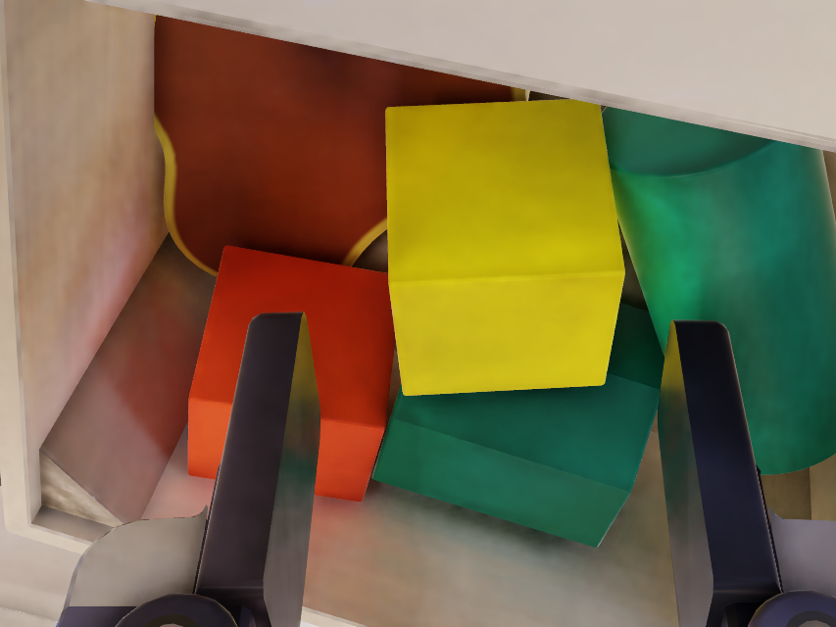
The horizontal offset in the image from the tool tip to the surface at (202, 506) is 5 centimeters left.
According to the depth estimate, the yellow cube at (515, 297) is 14 centimeters from the camera.
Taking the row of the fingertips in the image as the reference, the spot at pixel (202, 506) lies below it.
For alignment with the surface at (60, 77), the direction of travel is left.
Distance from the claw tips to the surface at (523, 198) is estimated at 2 centimeters.
